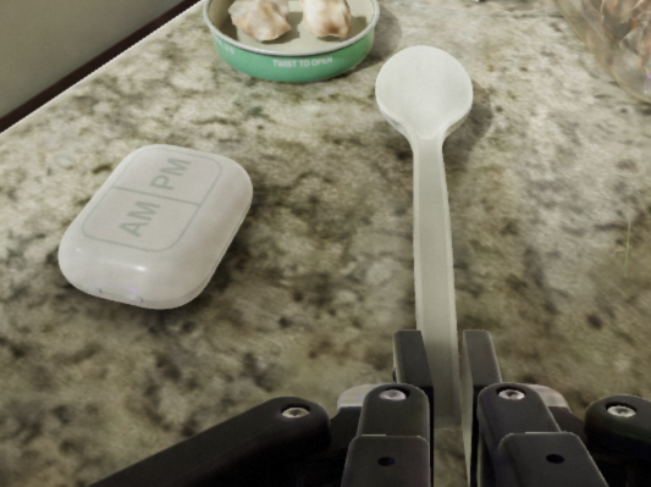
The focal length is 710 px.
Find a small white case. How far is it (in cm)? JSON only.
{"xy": [193, 210], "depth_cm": 20.7}
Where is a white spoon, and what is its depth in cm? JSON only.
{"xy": [424, 105], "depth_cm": 27.3}
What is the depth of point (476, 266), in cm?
22.7
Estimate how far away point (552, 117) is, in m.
0.285
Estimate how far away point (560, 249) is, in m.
0.234
